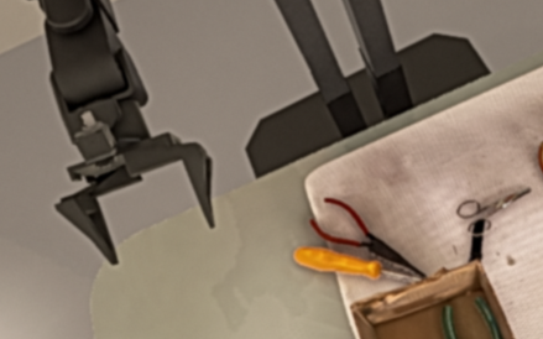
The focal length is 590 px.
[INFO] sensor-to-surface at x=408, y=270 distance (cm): 64.1
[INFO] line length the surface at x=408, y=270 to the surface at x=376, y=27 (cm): 43.1
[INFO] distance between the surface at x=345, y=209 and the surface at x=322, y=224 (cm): 3.7
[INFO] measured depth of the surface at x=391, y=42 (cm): 95.3
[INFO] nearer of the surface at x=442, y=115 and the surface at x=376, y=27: surface at x=442, y=115
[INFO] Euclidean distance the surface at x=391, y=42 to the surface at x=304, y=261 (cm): 43.7
